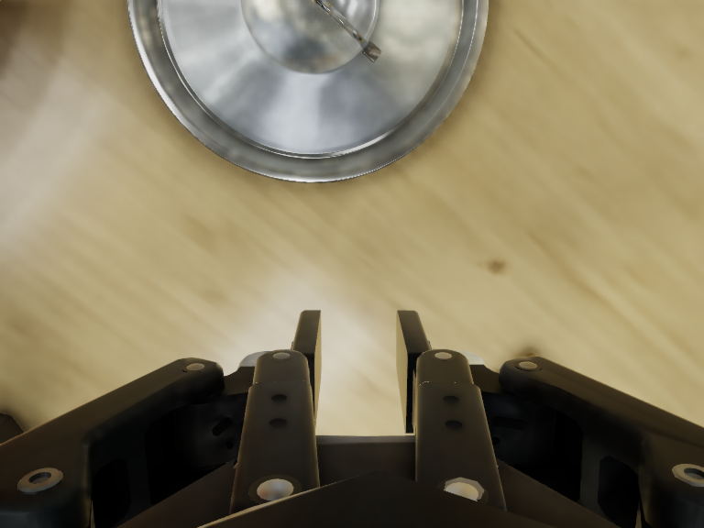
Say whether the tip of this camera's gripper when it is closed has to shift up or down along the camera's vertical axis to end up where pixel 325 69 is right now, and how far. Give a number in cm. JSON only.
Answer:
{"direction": "up", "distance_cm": 9.1}

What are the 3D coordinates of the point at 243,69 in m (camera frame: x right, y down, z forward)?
(-0.037, -0.066, 0.198)

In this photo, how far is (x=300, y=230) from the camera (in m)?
0.22

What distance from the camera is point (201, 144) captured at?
0.21 m

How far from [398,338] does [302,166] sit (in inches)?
3.00

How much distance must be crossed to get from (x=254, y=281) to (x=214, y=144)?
0.05 m

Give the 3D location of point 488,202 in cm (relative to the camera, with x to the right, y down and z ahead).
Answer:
(5.2, -2.4, 22.2)

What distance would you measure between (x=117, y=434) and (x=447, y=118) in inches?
6.18

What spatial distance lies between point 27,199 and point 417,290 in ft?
0.49

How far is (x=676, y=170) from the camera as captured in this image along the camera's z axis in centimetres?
22.4

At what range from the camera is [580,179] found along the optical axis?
22.2 centimetres

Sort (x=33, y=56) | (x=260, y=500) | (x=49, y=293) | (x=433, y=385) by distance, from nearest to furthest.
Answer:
1. (x=260, y=500)
2. (x=433, y=385)
3. (x=33, y=56)
4. (x=49, y=293)

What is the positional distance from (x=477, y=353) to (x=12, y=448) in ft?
0.58

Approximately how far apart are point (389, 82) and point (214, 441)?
13.5 cm

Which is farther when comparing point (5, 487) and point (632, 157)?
point (632, 157)

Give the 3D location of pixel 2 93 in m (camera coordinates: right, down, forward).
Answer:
(-0.121, -0.059, 0.200)

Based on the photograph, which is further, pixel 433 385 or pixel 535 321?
pixel 535 321

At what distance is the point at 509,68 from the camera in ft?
0.69

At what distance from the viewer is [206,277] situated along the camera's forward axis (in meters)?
0.22

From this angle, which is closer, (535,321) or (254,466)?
(254,466)

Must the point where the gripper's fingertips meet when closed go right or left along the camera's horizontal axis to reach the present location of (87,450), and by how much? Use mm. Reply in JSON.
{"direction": "left", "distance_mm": 47}

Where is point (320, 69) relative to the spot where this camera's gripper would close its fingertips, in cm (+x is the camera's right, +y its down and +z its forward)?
(-1.3, -9.1, 1.8)

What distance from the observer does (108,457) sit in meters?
0.10

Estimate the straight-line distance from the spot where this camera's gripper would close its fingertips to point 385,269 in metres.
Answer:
0.05

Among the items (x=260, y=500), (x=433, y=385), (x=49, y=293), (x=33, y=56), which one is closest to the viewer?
(x=260, y=500)

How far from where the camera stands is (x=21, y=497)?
0.08 metres

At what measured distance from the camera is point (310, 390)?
4.29 inches
